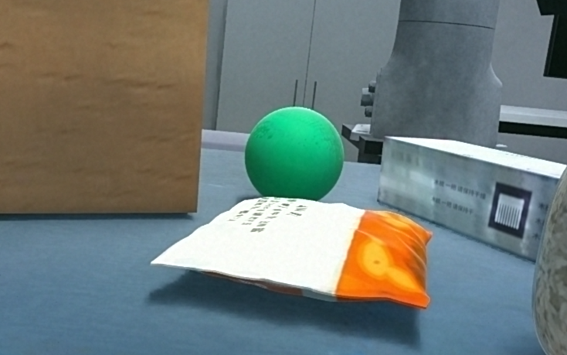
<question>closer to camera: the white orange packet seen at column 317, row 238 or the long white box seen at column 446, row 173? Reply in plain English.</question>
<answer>Between the white orange packet seen at column 317, row 238 and the long white box seen at column 446, row 173, the one closer to the camera is the white orange packet.</answer>
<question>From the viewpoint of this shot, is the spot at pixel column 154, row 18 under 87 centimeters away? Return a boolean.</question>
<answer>true</answer>
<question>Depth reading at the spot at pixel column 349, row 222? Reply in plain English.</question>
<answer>Looking through the camera, the spot at pixel column 349, row 222 is about 32.9 centimeters away.</answer>
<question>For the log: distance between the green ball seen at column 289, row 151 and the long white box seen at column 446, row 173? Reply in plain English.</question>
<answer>The direct distance between the green ball seen at column 289, row 151 and the long white box seen at column 446, row 173 works out to 10.0 centimeters.</answer>
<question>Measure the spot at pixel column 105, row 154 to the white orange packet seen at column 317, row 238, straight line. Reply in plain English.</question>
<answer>Measured point to point, the spot at pixel column 105, row 154 and the white orange packet seen at column 317, row 238 are 14.5 centimeters apart.</answer>
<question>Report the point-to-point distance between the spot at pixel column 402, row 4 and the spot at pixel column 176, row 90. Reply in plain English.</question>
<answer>From the spot at pixel column 402, row 4 to the spot at pixel column 176, row 90 it is 55.0 centimeters.</answer>
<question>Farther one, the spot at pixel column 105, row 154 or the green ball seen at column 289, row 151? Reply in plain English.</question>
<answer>Depth comparison of the spot at pixel column 105, row 154 and the green ball seen at column 289, row 151: the farther is the green ball seen at column 289, row 151.</answer>
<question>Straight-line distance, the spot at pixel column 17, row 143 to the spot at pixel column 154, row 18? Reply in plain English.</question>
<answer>The spot at pixel column 154, row 18 lies at a distance from the spot at pixel column 17, row 143 of about 9.2 centimeters.</answer>
